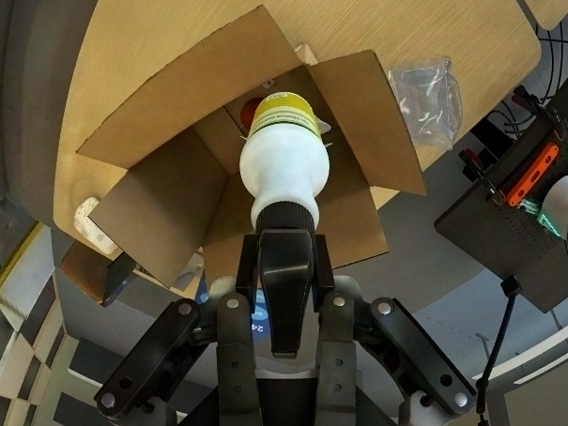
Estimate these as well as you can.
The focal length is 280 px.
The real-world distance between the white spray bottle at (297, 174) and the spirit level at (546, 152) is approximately 66.0cm.
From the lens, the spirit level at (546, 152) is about 44.0cm away.
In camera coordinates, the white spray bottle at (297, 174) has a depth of 17.2cm.
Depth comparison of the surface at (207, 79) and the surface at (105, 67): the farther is the surface at (105, 67).
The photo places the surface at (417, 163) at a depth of 30.2cm.
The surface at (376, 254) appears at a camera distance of 38.5cm.
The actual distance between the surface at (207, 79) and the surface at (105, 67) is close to 46.5cm.
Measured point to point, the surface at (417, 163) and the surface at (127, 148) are 39.3cm apart.
